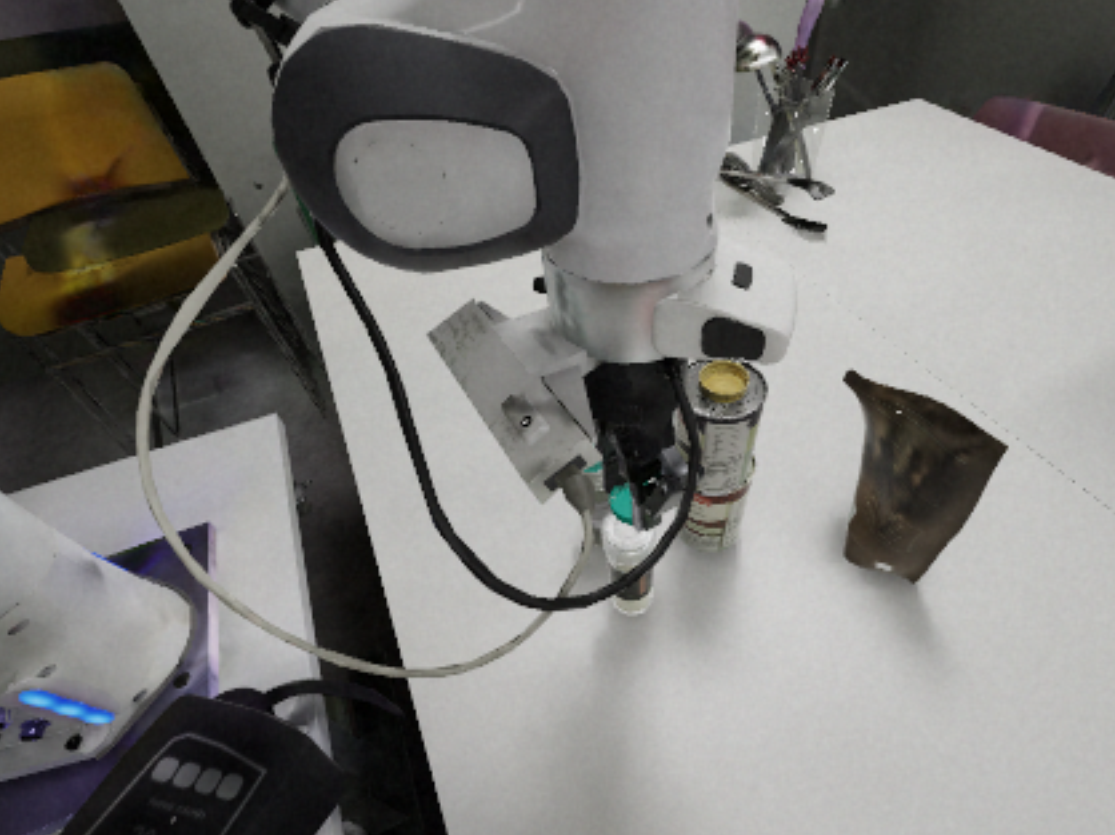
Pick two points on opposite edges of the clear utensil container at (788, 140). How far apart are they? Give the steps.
Actual span ≈ 13.0 cm
Edges: (755, 121), (823, 131)
Apparent span = √((823 − 755)² + (131 − 121)²) = 69 px
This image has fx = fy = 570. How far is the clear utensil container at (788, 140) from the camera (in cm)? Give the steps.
Distance = focal length × actual span / apparent span = 570 × 13.0 / 69 = 107.4 cm
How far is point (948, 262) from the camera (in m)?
0.956
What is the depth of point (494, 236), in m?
0.217
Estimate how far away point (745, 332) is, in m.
0.268
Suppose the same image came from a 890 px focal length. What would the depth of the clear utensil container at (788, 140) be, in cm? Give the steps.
Distance = focal length × actual span / apparent span = 890 × 13.0 / 69 = 167.7 cm
